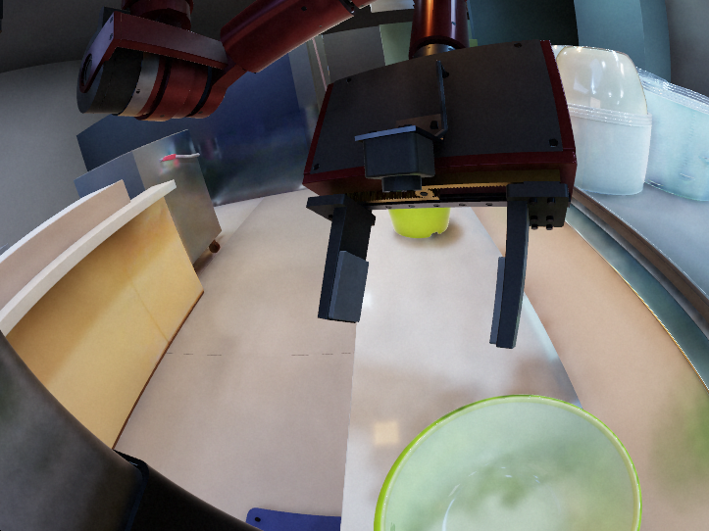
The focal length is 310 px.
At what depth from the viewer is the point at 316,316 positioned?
1561mm

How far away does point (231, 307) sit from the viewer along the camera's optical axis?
5.729 ft

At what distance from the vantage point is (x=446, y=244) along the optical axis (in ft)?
1.43

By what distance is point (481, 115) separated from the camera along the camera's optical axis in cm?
12.7

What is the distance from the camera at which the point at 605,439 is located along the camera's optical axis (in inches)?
3.49

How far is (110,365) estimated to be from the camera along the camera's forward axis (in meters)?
1.05

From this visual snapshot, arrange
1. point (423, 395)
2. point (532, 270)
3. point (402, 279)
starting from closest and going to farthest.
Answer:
1. point (423, 395)
2. point (532, 270)
3. point (402, 279)

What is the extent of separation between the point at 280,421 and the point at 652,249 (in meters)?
1.21

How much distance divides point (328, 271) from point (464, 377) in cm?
16.7

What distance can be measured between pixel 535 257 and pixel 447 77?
0.703ft

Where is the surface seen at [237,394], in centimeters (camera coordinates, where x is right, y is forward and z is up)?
(-50.3, 119.5, -55.6)

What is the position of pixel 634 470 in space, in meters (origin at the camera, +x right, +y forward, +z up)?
(0.112, 0.068, -0.084)

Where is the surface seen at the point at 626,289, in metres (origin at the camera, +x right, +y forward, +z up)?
(0.167, 0.139, -0.016)

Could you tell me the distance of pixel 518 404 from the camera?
0.391 ft

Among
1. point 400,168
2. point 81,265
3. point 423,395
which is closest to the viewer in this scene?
point 400,168

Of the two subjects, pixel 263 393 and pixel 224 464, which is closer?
pixel 224 464

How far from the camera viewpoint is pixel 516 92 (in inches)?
4.67

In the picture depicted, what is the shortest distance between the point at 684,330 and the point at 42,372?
151.6 cm

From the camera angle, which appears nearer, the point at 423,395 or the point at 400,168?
the point at 400,168

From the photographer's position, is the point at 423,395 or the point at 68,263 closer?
the point at 423,395

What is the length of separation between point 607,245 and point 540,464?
157 millimetres

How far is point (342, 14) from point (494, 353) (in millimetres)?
329

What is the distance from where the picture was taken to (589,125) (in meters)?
0.22
